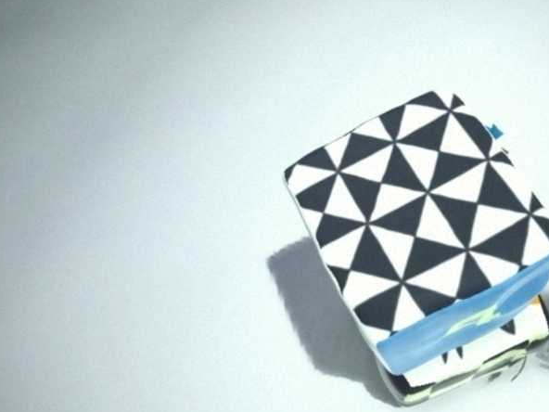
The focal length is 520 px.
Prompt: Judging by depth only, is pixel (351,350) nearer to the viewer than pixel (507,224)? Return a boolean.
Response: False

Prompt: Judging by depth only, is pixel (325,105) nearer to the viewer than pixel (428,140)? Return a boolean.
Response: False

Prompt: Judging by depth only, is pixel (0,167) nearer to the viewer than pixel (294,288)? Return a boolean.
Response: False

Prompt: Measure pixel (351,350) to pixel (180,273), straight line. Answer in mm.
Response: It comes to 136 millimetres.

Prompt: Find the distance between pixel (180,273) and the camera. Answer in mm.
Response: About 383 millimetres from the camera.

